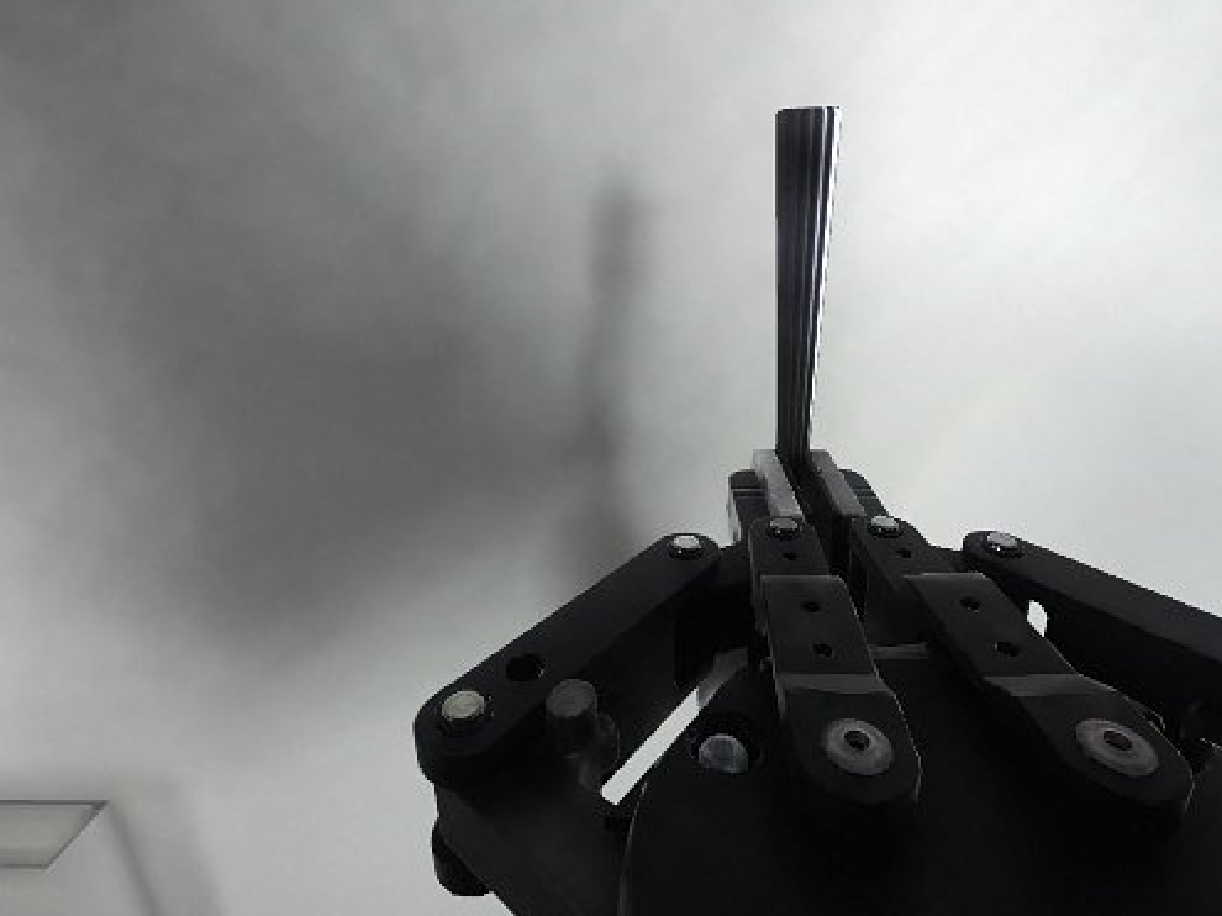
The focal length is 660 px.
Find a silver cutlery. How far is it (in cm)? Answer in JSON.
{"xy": [801, 265], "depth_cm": 15.5}
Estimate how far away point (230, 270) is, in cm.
25.3
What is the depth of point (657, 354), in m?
0.256
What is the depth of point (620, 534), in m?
0.281
